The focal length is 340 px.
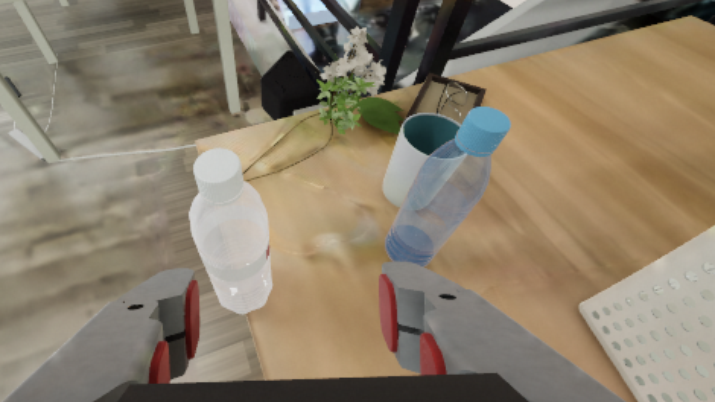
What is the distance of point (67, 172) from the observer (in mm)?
1197

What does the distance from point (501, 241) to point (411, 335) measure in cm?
38.3

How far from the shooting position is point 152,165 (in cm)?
131.0

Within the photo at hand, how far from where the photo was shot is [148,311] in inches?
4.33

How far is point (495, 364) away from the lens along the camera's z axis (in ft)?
0.313

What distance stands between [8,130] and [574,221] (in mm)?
2106

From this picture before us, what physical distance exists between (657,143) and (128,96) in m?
1.925

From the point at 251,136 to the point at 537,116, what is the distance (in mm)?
498

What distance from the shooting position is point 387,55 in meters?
0.937

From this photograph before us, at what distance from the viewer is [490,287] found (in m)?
0.464

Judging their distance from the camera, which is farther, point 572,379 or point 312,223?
point 312,223

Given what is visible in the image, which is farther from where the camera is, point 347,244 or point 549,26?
point 549,26

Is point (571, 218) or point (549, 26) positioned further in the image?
point (549, 26)

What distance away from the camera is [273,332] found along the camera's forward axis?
0.373 metres

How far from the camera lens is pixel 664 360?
0.391 m

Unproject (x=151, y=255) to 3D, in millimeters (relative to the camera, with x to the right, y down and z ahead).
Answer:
(-763, 197, 1098)

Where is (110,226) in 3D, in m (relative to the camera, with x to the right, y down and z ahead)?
(-0.963, 0.099, 1.118)

